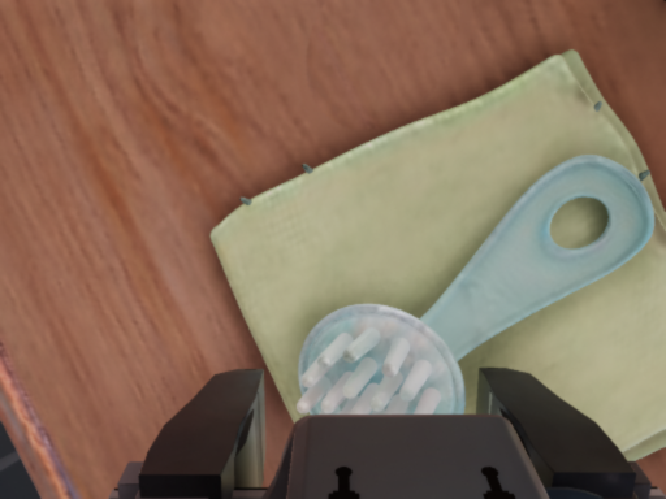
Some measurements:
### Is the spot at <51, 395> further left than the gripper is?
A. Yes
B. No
A. Yes

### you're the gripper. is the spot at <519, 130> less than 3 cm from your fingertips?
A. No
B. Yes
A. No

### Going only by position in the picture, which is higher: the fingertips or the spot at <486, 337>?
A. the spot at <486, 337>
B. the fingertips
A. the spot at <486, 337>

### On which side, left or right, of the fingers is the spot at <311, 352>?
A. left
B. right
A. left

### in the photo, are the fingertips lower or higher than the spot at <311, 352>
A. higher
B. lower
B. lower

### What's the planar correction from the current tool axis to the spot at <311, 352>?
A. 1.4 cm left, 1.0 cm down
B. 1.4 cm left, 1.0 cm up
B. 1.4 cm left, 1.0 cm up

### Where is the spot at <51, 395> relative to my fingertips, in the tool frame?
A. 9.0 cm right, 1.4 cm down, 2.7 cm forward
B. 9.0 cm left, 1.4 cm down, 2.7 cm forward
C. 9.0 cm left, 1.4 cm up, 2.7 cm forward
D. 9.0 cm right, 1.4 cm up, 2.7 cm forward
B. 9.0 cm left, 1.4 cm down, 2.7 cm forward

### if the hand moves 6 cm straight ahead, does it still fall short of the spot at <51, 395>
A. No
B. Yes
A. No

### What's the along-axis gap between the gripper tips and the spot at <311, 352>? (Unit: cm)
0.6 cm.

